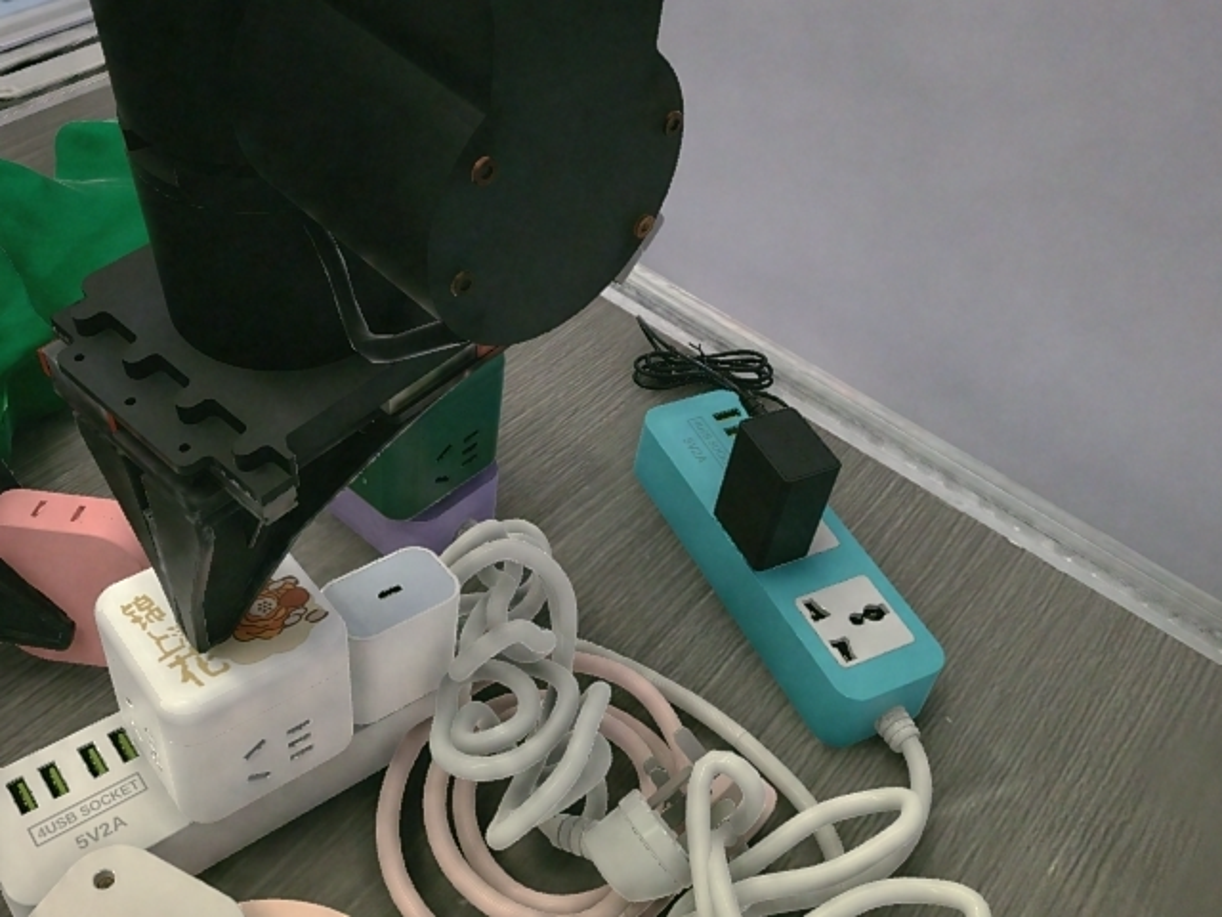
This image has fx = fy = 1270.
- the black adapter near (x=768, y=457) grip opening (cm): 4.2
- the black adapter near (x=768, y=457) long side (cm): 6.3
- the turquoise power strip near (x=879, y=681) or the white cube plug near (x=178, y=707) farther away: turquoise power strip
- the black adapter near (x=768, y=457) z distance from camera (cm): 45.6
